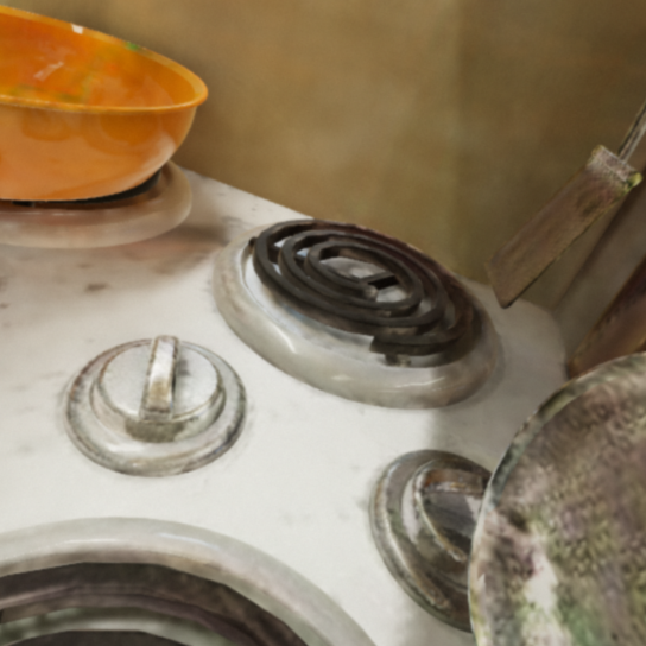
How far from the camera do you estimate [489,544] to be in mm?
65

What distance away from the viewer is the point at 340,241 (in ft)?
0.774

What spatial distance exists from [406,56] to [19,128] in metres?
0.180

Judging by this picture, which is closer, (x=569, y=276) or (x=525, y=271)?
(x=525, y=271)

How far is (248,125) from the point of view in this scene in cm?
28.1

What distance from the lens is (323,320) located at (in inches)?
7.25

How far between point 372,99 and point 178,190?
113mm

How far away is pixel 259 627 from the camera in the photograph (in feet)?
0.292

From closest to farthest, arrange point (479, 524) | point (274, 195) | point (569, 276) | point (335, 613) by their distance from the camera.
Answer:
point (479, 524) → point (335, 613) → point (569, 276) → point (274, 195)

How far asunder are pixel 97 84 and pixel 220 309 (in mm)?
170

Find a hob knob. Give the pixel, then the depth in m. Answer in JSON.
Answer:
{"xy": [128, 399], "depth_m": 0.131}

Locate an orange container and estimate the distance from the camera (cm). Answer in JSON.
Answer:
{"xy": [103, 118], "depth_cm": 16.6}

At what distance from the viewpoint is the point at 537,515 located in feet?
0.202

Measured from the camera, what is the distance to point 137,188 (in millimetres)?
227

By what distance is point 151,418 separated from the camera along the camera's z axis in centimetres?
12.8

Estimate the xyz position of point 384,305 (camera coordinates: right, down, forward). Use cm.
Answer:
(2.5, -0.7, 19.7)

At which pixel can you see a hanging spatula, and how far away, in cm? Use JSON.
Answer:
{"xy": [610, 181], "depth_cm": 11.0}

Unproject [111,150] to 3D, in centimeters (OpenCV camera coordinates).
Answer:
(-7.7, -6.3, 17.7)

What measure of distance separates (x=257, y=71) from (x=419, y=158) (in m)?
0.102

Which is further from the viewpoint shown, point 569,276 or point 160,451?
point 569,276
